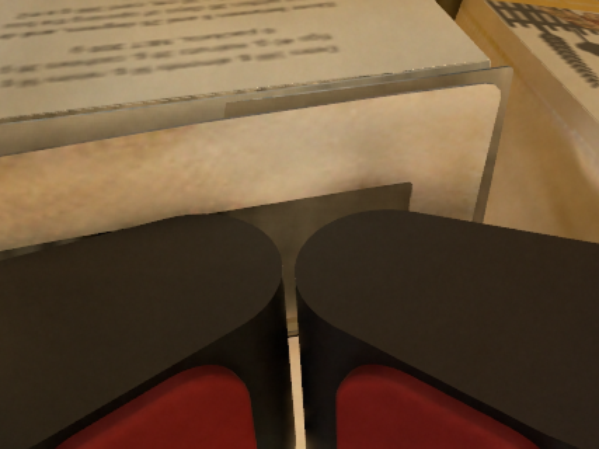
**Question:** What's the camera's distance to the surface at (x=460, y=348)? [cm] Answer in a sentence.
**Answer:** The distance from the camera to the surface at (x=460, y=348) is 8.0cm.

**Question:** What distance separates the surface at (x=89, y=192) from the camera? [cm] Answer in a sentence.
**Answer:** In camera coordinates, the surface at (x=89, y=192) has a depth of 9.7cm.

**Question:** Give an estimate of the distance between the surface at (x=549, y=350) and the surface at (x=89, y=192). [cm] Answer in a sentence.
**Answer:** Measured point to point, the surface at (x=549, y=350) and the surface at (x=89, y=192) are 6.2cm apart.

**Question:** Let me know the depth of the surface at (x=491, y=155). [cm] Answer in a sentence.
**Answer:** The scene depth at the surface at (x=491, y=155) is 12.1cm.

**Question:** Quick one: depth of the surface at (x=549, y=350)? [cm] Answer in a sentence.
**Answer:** In this image, the depth of the surface at (x=549, y=350) is roughly 7.9cm.

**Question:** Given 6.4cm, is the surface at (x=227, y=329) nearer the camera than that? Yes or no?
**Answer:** No

